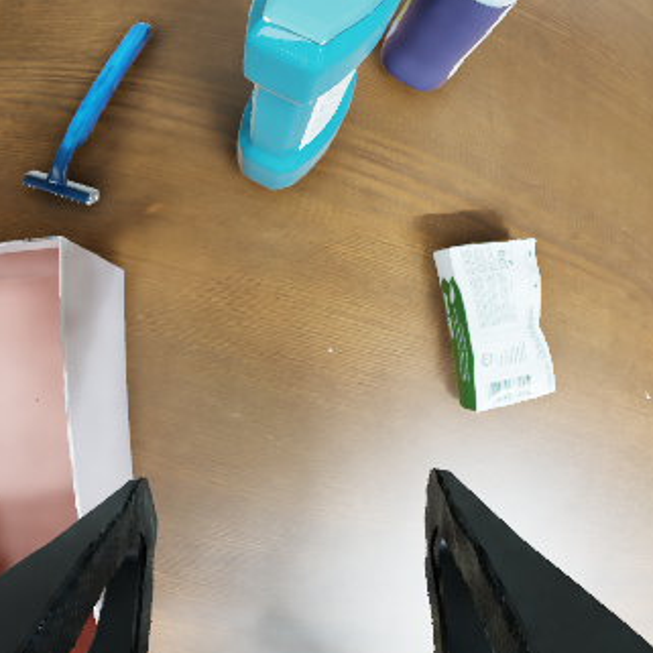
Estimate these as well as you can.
1. Estimate the distance between the camera and the spot at column 641, row 82. Answer in inches.
11.7
2. Between the teal mouthwash bottle at pixel column 295, row 25 and the spot at column 570, row 259, which is further from where the shot was taken?
spot at column 570, row 259
3. What depth does the camera see the pump bottle at pixel column 432, row 37 at, in inches?
8.1
4. Calculate the distance from the spot at column 647, row 328 to the teal mouthwash bottle at pixel column 295, row 25. Answer in inches.
12.0
5. need distance the spot at column 570, row 259 to the pump bottle at pixel column 432, row 37
Answer in inches.
6.2
6. Depth estimate for the spot at column 39, row 141, please. Answer in inches.
8.6
